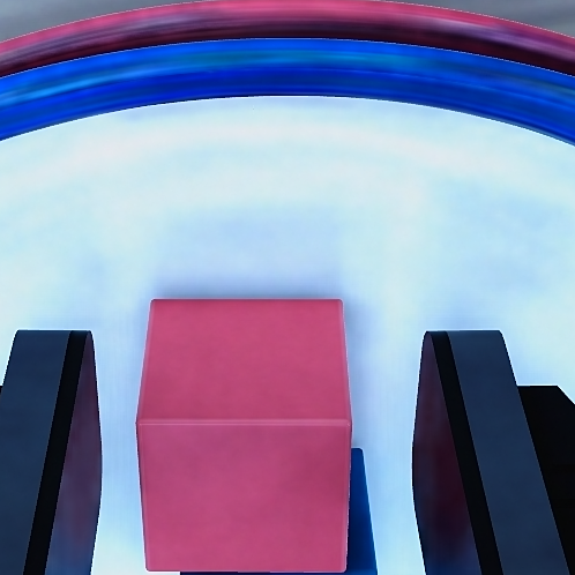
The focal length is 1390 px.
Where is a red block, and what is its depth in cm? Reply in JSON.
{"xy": [263, 375], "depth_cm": 13.5}
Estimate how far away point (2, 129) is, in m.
0.106
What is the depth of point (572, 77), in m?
0.102
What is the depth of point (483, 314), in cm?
14.8
